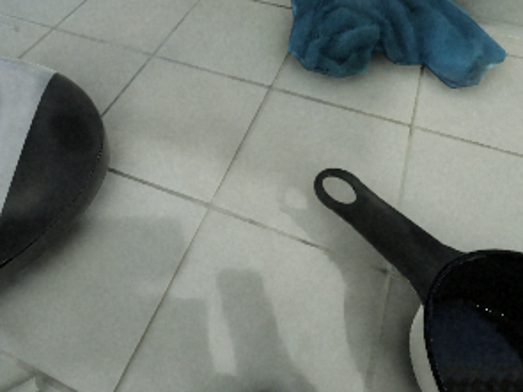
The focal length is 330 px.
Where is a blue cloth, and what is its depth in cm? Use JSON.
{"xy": [445, 39], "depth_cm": 26.3}
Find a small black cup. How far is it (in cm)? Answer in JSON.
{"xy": [509, 380], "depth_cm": 15.7}
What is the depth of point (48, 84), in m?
0.22
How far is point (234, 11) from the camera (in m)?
0.33
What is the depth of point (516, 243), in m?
0.20
